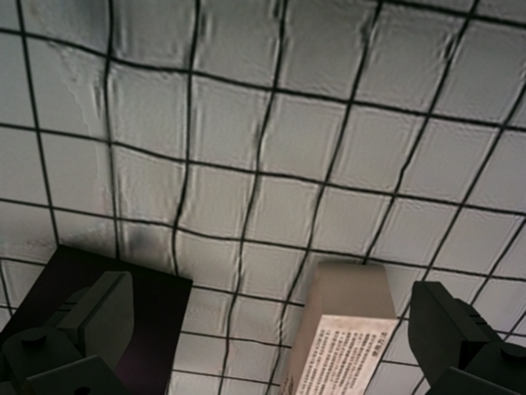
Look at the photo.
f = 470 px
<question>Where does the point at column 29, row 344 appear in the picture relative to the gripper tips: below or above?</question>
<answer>Below.</answer>
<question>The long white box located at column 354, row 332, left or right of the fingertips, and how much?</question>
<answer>0.046 m to the right.</answer>
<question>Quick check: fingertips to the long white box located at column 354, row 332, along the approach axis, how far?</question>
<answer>0.096 m.</answer>
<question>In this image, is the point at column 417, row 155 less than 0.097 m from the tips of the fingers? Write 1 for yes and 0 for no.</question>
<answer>0</answer>
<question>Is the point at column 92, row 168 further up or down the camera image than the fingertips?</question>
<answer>Up.</answer>
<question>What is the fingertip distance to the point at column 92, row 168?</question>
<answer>0.146 m.</answer>
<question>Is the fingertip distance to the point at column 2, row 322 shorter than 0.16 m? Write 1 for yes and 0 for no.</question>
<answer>0</answer>
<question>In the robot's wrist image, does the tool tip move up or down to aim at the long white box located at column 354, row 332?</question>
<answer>Down.</answer>
